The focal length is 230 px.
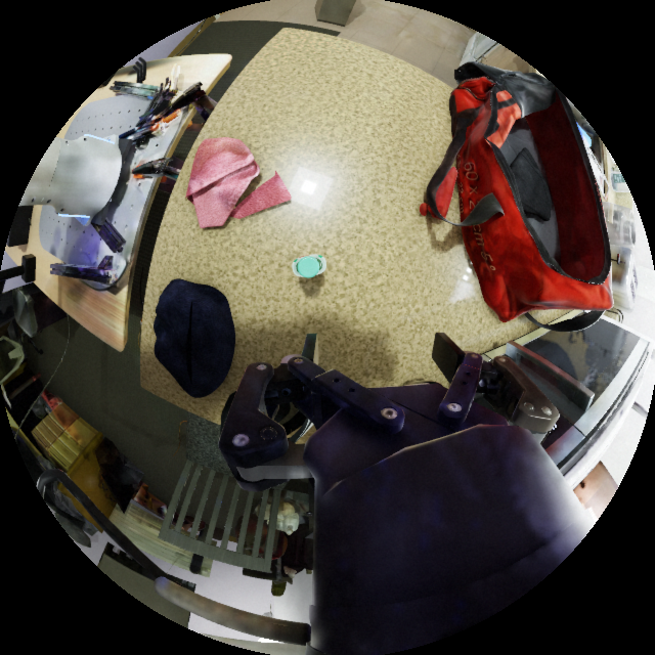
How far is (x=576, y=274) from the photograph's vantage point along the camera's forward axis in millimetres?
298

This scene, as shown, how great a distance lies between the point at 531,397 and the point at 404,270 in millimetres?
300

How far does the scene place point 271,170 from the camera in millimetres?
280

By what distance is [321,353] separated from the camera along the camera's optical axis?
381 mm

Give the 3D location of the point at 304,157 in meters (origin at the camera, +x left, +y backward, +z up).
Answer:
(0.035, -0.276, 0.256)

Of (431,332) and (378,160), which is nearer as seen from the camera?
(378,160)

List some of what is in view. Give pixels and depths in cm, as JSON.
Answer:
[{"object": "pink cloth", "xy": [220, 177], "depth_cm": 25.0}, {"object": "dark cloth", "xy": [208, 348], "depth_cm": 31.8}, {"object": "red duffel bag", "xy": [524, 253], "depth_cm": 21.7}]

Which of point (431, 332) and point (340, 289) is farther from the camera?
point (431, 332)

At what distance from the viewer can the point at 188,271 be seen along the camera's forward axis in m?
0.321

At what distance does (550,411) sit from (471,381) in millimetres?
43

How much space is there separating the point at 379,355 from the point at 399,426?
0.329 metres

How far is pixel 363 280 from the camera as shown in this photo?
34.6cm

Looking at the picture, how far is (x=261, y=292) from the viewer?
34.2 centimetres

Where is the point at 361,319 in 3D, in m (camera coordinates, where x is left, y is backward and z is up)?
(-0.055, -0.366, 0.012)

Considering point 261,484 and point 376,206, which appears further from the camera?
point 376,206

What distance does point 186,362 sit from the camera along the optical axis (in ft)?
1.013

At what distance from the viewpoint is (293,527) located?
3.299ft

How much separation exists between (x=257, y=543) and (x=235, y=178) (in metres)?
1.119
